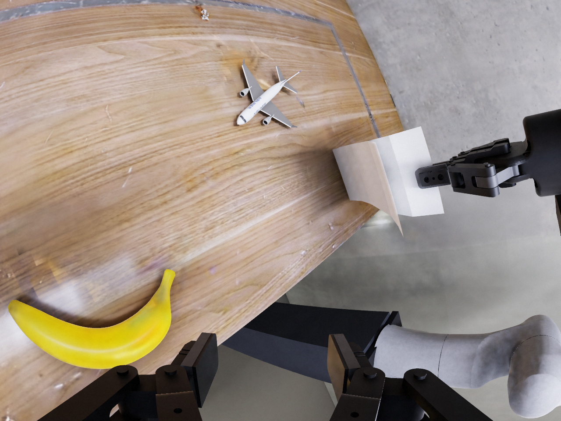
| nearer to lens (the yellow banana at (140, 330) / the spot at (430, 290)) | yellow banana at (140, 330) |
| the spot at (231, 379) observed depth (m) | 1.22 |
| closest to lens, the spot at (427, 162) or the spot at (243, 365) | spot at (427, 162) |
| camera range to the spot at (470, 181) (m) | 0.20 |
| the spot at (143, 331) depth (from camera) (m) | 0.22 |
